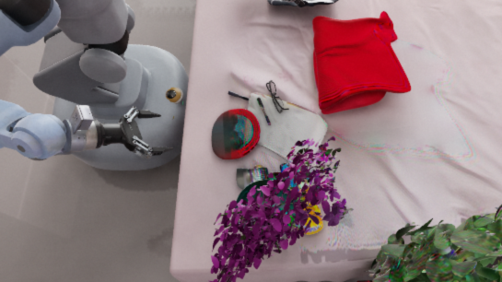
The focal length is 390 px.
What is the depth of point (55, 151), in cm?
85.0
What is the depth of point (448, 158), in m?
1.288
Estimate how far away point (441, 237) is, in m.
0.801
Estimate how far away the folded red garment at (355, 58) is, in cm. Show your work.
Actual size ≈ 28.7 cm
Endpoints: (313, 67), (393, 50)
Size in pixels = √((393 − 313)² + (67 − 50)²) = 82 px
Distance = focal length × actual size / size in pixels = 390 × 28.7 / 82 = 136.5 cm
